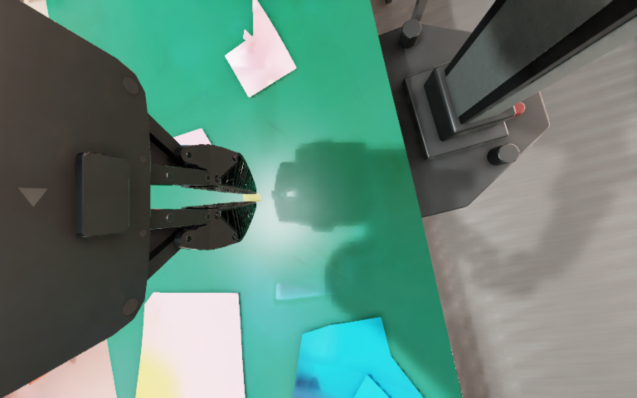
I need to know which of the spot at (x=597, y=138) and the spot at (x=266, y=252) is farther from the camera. The spot at (x=597, y=138)
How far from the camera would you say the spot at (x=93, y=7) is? 0.270m
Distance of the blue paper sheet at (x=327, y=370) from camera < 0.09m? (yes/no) No
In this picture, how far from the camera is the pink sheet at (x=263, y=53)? 0.230m
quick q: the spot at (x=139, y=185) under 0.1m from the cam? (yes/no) Yes
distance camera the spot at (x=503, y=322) 0.860m
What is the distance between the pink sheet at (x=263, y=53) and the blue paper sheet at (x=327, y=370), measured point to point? 0.345m
